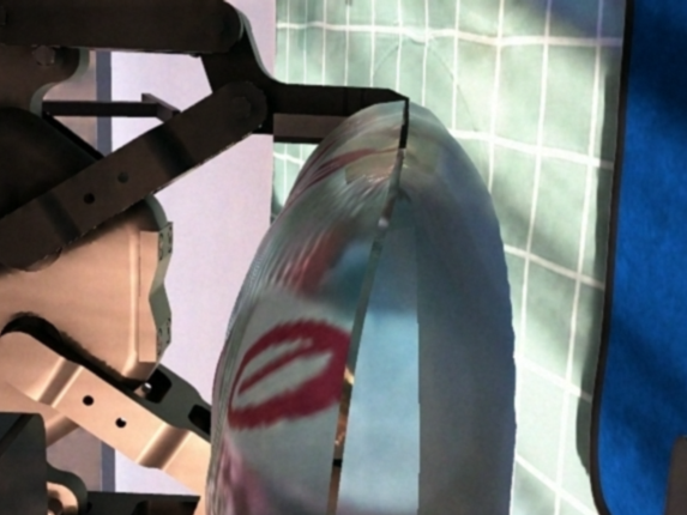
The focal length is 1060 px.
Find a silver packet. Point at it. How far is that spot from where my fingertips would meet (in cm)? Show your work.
Where the fingertips would meet: at (361, 469), depth: about 15.1 cm
Silver packet: at (432, 380), depth: about 11.8 cm
Ahead = object depth - fingertip depth = 11.8 - 15.1 = -3.3 cm
Right of the fingertips: about 1.0 cm
Down from the fingertips: about -1.7 cm
Distance = sqrt(ahead^2 + right^2 + down^2) = sqrt((-3.3)^2 + 1.0^2 + (-1.7)^2) = 3.8 cm
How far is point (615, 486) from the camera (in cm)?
40.3
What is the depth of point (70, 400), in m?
0.24
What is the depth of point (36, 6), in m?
0.23
